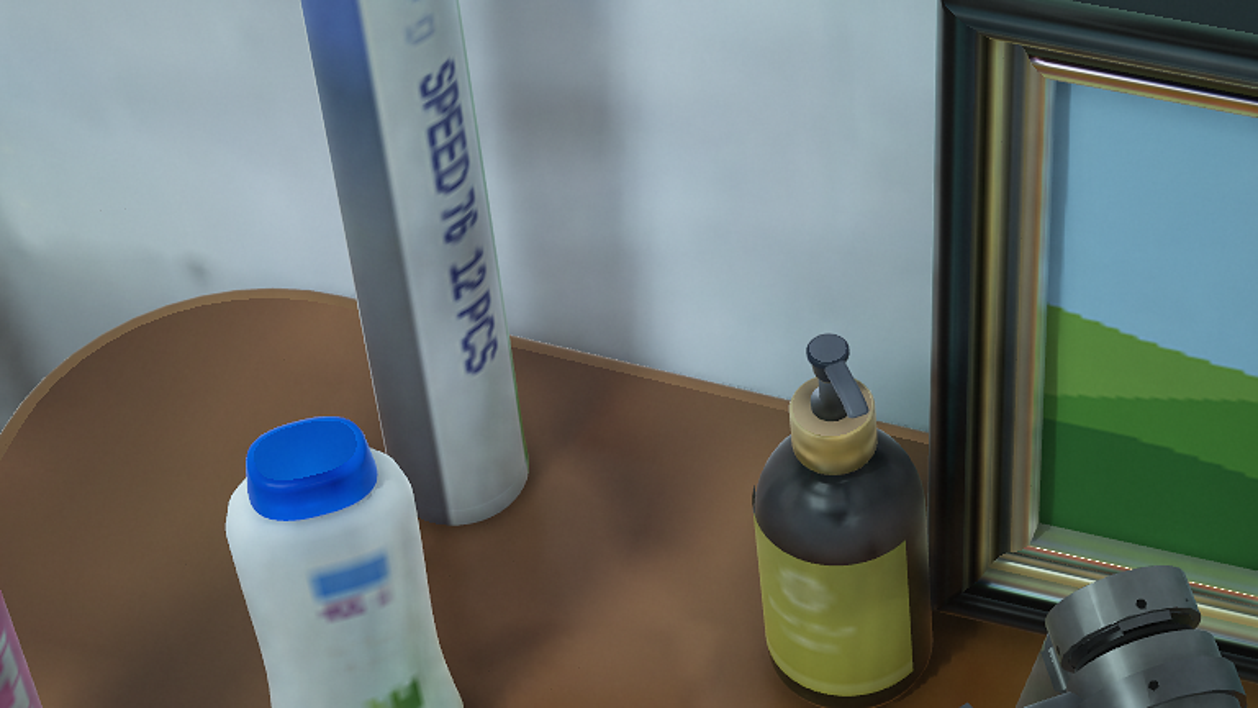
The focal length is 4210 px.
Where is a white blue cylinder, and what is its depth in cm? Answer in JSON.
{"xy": [457, 467], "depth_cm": 195.1}
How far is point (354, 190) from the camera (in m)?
1.815
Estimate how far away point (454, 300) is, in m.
1.866
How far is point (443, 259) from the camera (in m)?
1.843
